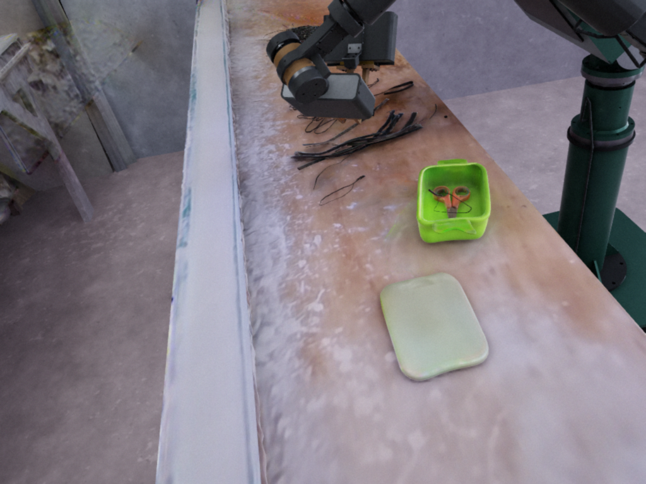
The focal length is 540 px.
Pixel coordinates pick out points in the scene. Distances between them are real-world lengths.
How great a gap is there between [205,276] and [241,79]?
90.6 cm

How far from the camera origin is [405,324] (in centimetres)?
71.7

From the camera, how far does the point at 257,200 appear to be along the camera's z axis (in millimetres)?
1035

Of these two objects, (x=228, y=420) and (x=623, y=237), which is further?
(x=623, y=237)

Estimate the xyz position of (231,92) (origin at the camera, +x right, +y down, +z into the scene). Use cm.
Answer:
(-24.5, -40.0, 143.3)

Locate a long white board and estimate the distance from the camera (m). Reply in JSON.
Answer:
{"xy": [199, 328], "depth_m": 0.727}

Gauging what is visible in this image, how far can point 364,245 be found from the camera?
0.879 meters

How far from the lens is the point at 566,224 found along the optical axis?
4.634 ft

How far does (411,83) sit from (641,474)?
3.348 feet

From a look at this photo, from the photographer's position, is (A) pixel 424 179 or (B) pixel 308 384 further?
(A) pixel 424 179

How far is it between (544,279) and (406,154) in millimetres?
420

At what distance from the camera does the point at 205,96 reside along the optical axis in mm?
1349

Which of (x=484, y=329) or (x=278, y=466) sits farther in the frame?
(x=484, y=329)

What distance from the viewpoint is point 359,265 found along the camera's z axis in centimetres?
84.3

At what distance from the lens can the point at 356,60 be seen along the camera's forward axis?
1.022 meters

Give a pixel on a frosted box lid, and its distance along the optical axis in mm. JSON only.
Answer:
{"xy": [431, 311], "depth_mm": 728}

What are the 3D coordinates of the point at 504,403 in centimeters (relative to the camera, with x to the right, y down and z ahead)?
(20.9, 18.6, 61.8)

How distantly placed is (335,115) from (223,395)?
0.543m

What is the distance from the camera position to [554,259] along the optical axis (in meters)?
0.784
